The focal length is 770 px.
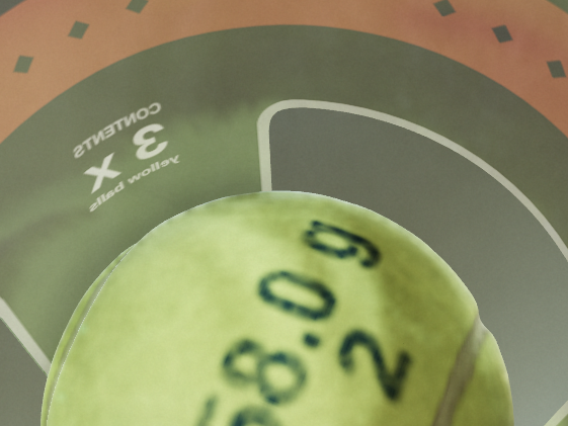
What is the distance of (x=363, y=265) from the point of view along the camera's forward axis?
9.2cm

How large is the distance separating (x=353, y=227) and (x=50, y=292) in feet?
0.14

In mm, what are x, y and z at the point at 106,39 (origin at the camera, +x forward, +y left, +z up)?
(89, 20, 20)

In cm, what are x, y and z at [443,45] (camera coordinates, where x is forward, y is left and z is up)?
(9.1, -1.9, 2.0)

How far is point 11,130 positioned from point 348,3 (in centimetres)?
4.1

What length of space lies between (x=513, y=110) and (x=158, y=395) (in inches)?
2.05

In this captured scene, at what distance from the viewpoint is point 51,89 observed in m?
0.09

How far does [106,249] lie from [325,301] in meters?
0.04

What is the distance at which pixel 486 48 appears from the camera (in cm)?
8.7

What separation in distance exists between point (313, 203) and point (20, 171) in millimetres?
37

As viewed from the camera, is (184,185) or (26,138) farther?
(184,185)

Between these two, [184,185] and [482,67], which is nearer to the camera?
[482,67]

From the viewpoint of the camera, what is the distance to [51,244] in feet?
0.34

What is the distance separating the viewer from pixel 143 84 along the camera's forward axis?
9.7 centimetres

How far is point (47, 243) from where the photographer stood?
0.10m

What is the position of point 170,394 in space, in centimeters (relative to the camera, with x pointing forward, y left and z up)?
(8.4, 1.2, -2.0)

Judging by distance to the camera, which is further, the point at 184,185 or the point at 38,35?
the point at 184,185

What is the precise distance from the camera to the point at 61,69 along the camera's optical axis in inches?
3.43

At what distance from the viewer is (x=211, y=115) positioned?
0.11m

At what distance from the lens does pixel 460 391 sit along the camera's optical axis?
0.09m
